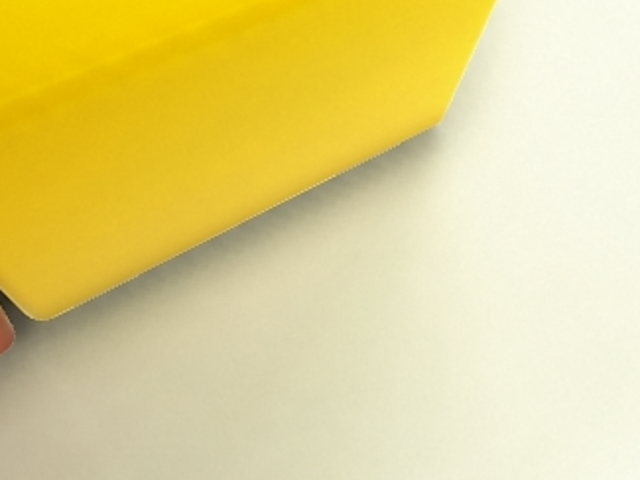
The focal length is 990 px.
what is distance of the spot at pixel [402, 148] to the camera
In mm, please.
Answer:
119
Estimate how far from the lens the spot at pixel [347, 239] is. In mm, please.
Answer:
116
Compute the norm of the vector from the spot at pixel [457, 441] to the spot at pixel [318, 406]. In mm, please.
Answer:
16
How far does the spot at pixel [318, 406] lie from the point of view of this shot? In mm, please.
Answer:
111
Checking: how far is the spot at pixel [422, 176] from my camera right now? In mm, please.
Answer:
118
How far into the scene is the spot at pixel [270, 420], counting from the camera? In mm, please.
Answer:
110
